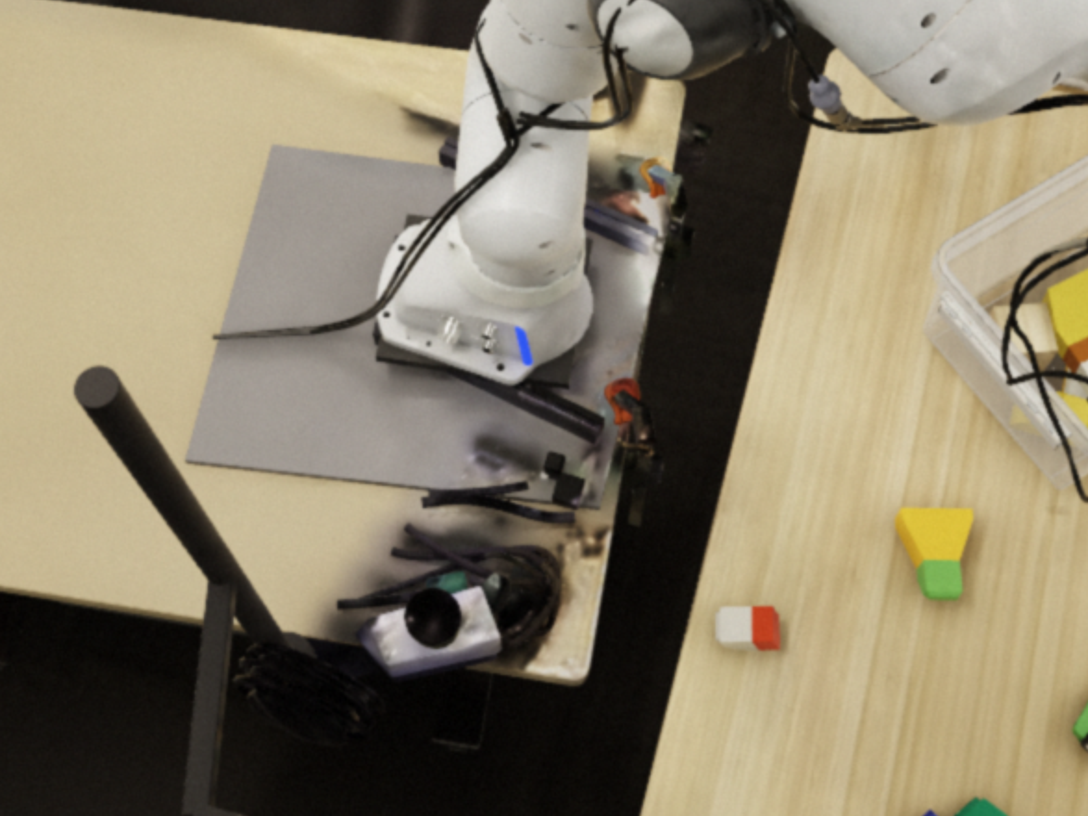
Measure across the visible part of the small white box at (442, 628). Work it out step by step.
Physical span ≈ 12.8 cm
Opposite edges: (363, 646), (492, 617)
Span in the image = √((492 − 363)² + (646 − 617)²) = 132 px
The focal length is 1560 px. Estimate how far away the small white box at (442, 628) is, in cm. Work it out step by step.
Distance from the camera = focal length × physical span / span in the image = 1560 × 12.8 / 132 = 151.3 cm
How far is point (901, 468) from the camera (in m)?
1.482
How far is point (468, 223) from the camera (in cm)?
126.5
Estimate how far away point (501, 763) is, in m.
2.251
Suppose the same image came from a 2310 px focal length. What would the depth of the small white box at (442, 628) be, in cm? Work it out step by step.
Distance from the camera = focal length × physical span / span in the image = 2310 × 12.8 / 132 = 224.0 cm
